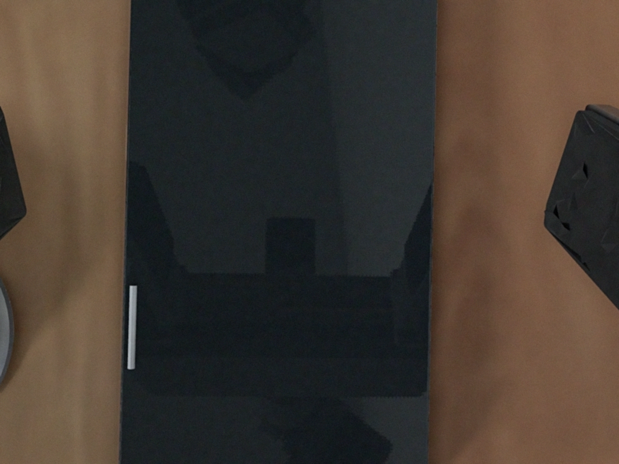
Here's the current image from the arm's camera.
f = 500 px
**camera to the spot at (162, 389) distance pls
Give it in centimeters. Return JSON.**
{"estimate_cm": 12.3}

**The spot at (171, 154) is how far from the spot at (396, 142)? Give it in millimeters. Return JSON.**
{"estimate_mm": 56}

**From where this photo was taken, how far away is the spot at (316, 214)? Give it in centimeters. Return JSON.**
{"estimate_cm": 12.4}

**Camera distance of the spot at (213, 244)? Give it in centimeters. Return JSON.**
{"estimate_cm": 12.3}

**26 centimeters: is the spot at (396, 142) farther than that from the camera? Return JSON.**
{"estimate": false}

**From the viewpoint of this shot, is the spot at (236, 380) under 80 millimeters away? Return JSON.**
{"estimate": false}

